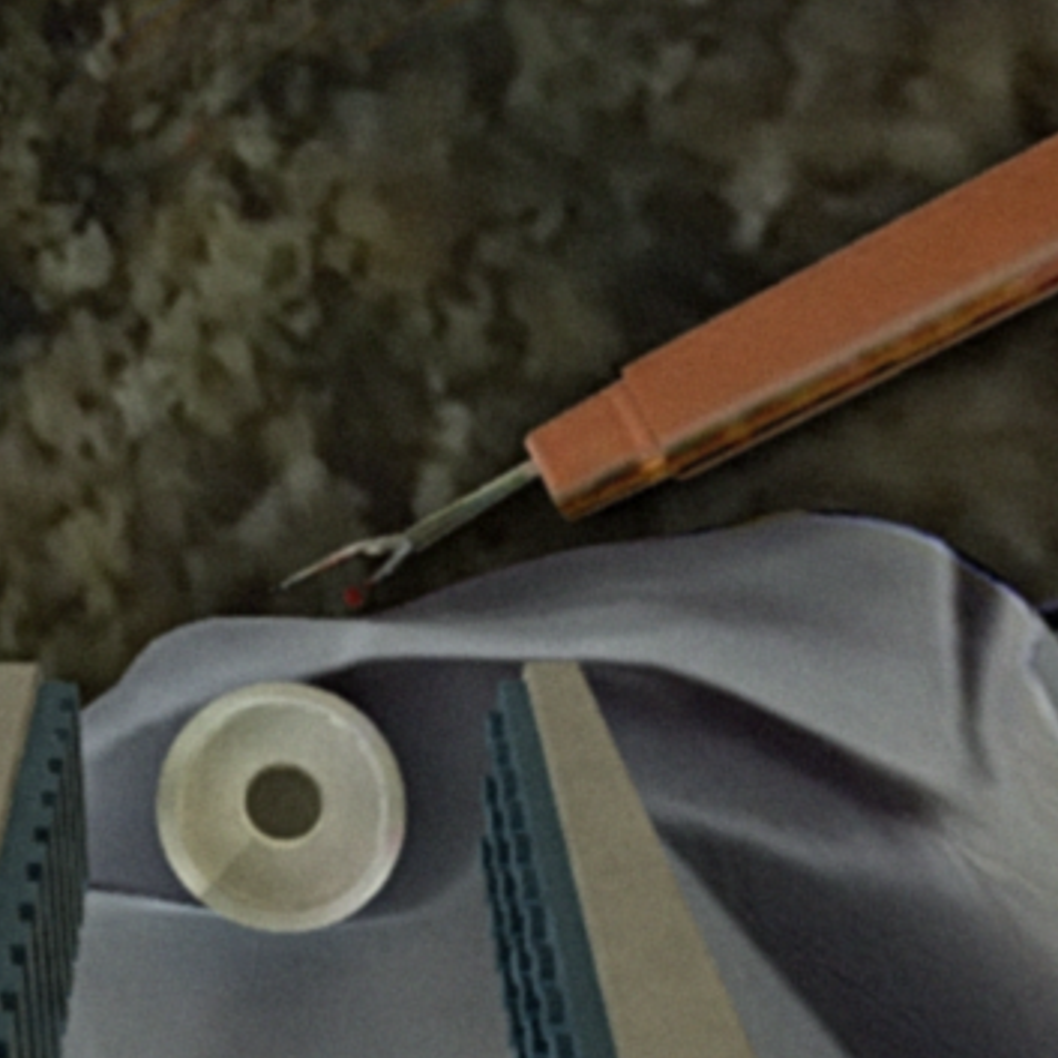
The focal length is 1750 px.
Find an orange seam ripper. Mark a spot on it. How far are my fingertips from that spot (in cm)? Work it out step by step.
Where the fingertips would meet: pixel (282, 782), depth ≈ 14.1 cm
Orange seam ripper: pixel (942, 280), depth ≈ 19.8 cm
Ahead = object depth − fingertip depth = 19.8 − 14.1 = 5.7 cm
Right of the fingertips ≈ 7.5 cm
Down from the fingertips ≈ -5.1 cm
Total distance = √(ahead² + right² + down²) = √(5.7² + 7.5² + (-5.1)²) = 10.7 cm
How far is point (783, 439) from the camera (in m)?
0.210
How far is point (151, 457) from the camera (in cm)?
23.9
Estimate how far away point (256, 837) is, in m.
0.147
